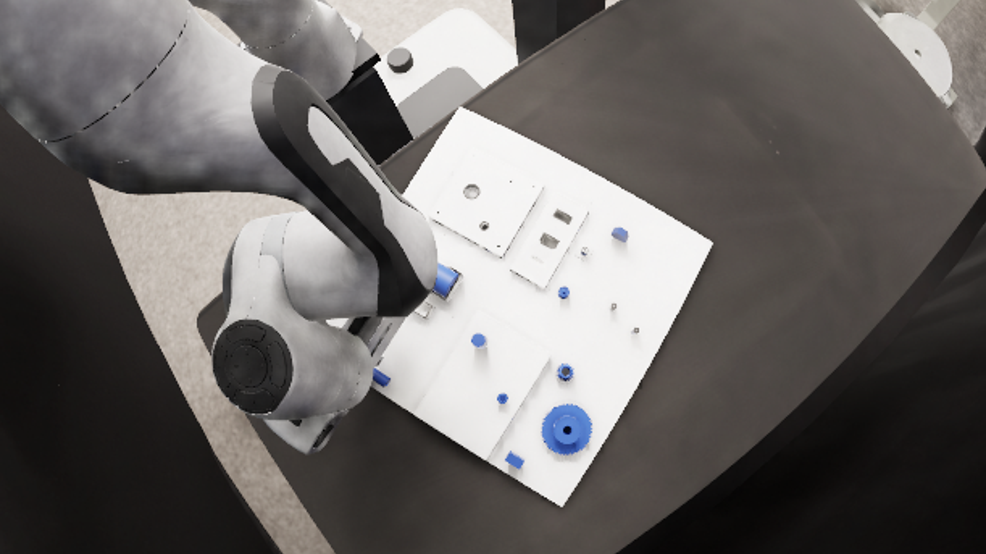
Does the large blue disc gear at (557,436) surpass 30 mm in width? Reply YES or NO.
YES
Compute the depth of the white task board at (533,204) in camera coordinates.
about 668 mm
